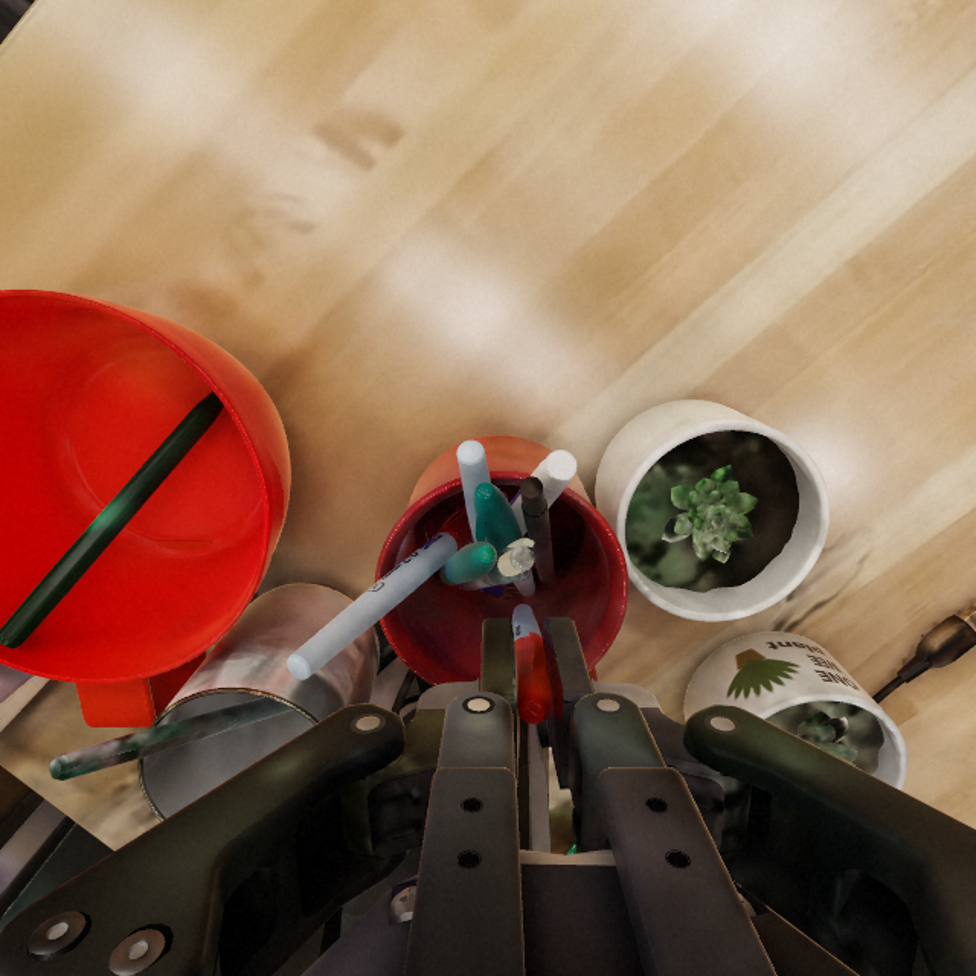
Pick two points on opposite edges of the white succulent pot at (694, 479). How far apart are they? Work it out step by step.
Actual size ≈ 9.1 cm
Edges: (667, 402), (763, 608)
Size in the image = sqrt((763 - 667)^2 + (608 - 402)^2) = 227 px
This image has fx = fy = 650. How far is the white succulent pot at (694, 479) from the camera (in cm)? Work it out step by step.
Depth = focal length * actual size / size in the image = 650 * 9.1 / 227 = 26.1 cm
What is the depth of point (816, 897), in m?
0.095
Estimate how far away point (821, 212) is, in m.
0.266
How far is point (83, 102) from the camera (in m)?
0.254
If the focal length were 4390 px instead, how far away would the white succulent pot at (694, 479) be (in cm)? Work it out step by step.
Depth = focal length * actual size / size in the image = 4390 * 9.1 / 227 = 176.0 cm
